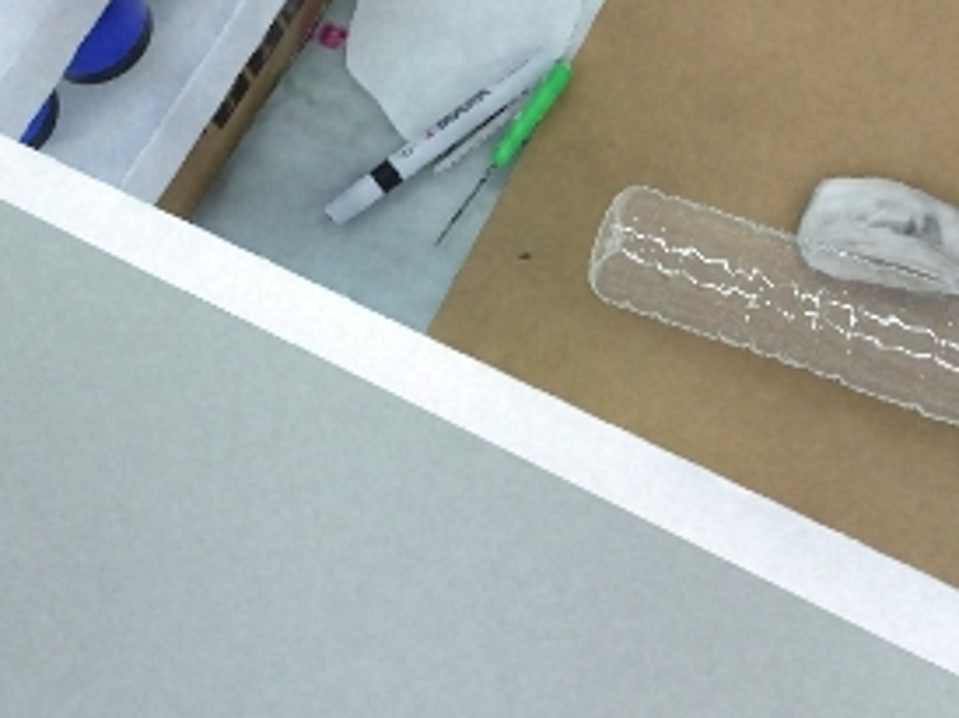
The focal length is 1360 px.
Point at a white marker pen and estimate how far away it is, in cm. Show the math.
Pixel: (509, 82)
Edge pixels: (378, 182), (548, 55)
Size in pixels = √((548 - 378)² + (182 - 55)²) = 212 px
Actual size ≈ 11.4 cm
Distance from the camera = focal length × actual size / size in pixels = 1360 × 11.4 / 212 = 73.1 cm
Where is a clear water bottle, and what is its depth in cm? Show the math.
Pixel: (911, 359)
Edge pixels: (829, 377), (869, 259)
Size in pixels = √((869 - 829)² + (377 - 259)²) = 125 px
Actual size ≈ 5.6 cm
Distance from the camera = focal length × actual size / size in pixels = 1360 × 5.6 / 125 = 60.9 cm
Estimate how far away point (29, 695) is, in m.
0.203
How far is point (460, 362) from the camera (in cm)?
20.9
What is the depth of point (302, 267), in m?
0.723
